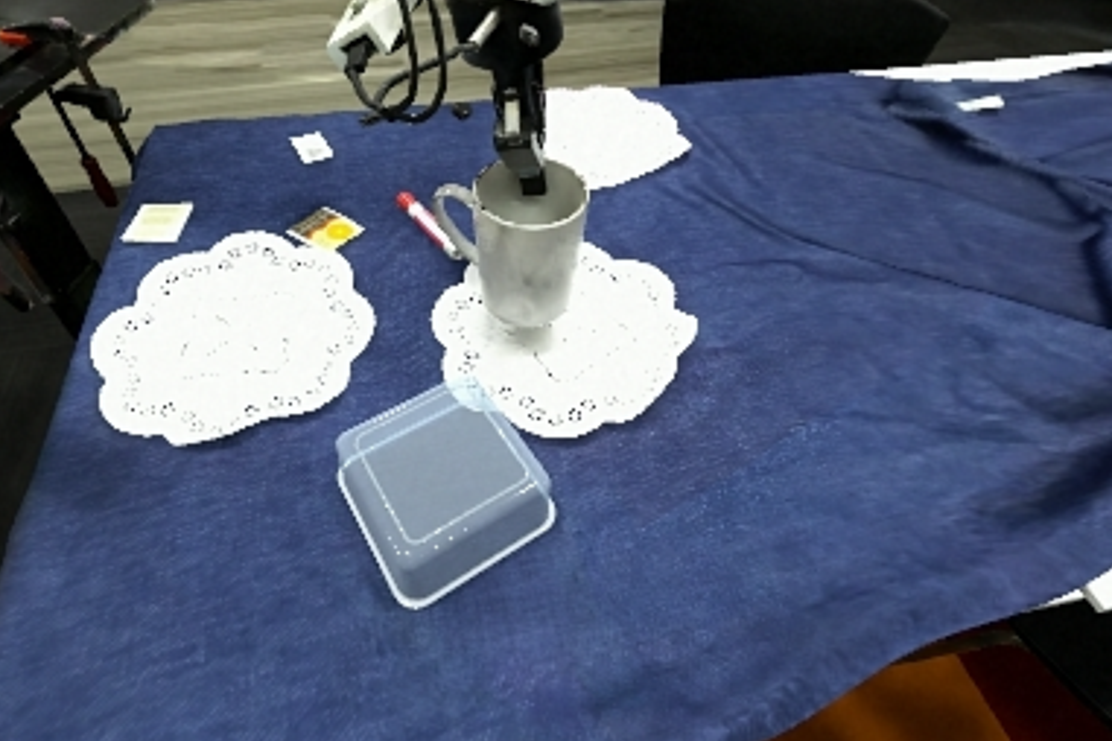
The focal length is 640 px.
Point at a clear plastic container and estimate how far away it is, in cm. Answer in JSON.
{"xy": [485, 497], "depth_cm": 43.5}
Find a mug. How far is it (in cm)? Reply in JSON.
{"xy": [520, 272], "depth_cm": 50.0}
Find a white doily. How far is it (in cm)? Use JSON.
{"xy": [205, 398], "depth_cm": 55.2}
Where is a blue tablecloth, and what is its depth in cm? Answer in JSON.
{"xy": [1078, 246], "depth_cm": 71.6}
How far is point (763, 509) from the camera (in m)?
0.49
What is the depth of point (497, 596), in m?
0.45
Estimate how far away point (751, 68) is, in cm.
121.8
